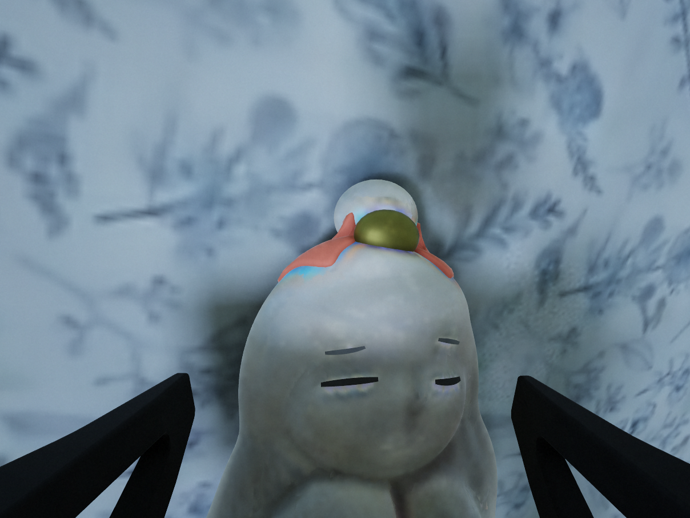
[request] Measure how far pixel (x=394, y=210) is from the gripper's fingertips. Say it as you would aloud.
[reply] two inches
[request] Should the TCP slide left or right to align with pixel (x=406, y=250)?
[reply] right
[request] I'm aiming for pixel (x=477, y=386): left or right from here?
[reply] right
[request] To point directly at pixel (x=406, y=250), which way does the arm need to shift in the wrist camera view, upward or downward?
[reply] up
